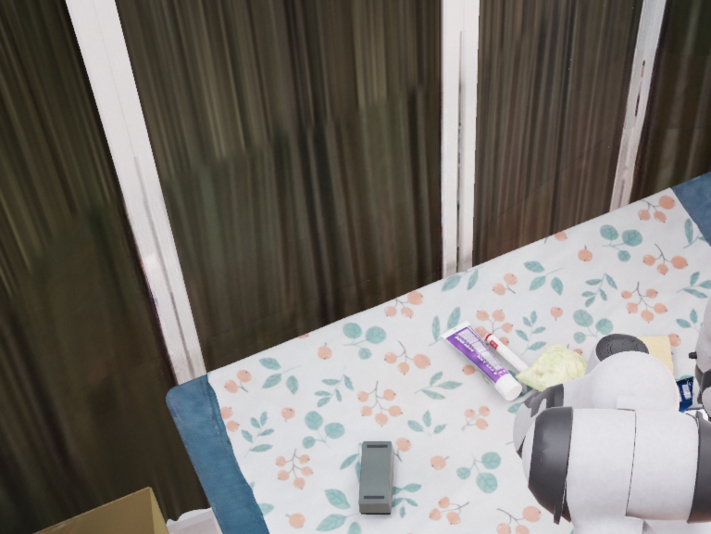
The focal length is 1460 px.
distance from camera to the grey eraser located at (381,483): 7.3 ft
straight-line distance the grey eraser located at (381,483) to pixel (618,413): 2.5 ft
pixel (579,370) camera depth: 7.7 ft
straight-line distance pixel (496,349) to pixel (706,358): 1.4 ft
